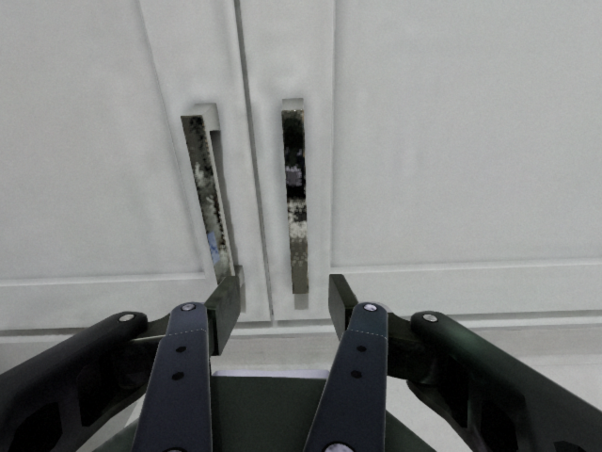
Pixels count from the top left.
### Estimate depth: the surface at (393, 157). Answer in inches. Answer in JSON.
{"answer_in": 7.8}

### From the camera, how far is the surface at (70, 3) in inches? Answer in JSON.
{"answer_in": 6.0}

### Distance of the surface at (283, 22) from camera < 12 inches? Answer in JSON.
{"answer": true}

### Of the surface at (482, 153) and the surface at (473, 236), which sits deeper in the scene? Answer in JSON.
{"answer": "surface at (473, 236)"}

### Is the surface at (244, 153) more than 20 inches from where the picture was taken? Answer in JSON.
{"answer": false}

